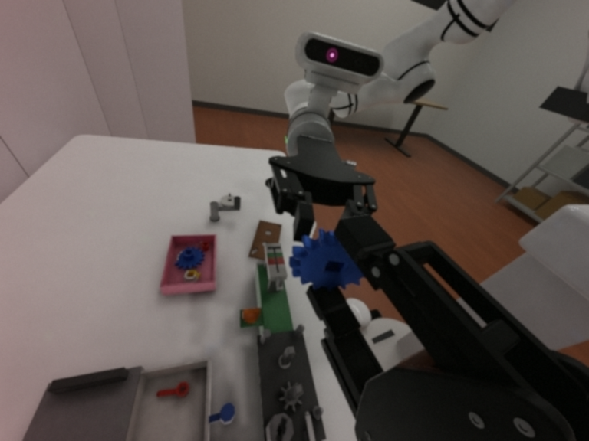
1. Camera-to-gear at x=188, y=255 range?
~0.350 m
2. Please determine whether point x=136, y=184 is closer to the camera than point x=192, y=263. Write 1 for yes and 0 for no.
0
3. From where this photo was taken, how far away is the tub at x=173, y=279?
~0.336 m
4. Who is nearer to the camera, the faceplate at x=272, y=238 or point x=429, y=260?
point x=429, y=260
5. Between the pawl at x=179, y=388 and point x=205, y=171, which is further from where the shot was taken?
point x=205, y=171
